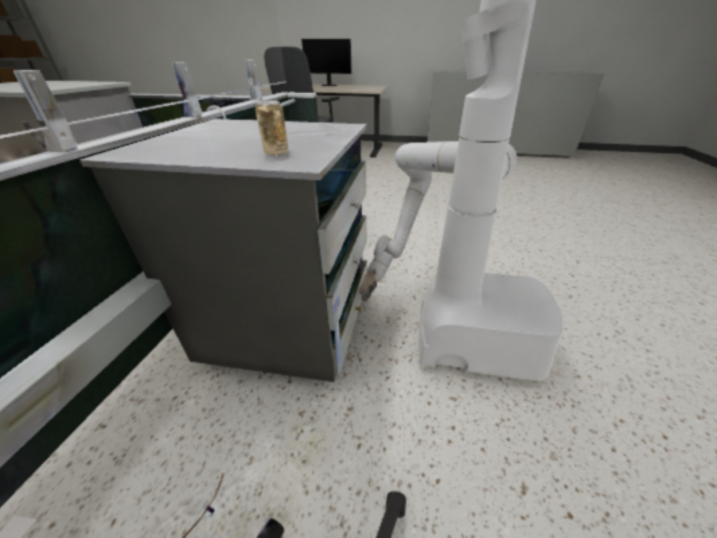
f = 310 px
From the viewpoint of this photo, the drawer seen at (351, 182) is 1.054 m away.
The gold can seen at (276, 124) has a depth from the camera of 0.772 m.
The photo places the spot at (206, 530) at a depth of 0.856 m.
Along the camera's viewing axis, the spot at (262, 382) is 1.230 m out.
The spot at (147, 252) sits 0.952 m from the camera.
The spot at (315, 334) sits 1.016 m from the camera.
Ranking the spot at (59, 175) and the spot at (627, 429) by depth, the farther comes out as the spot at (627, 429).
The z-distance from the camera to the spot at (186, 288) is 1.010 m.
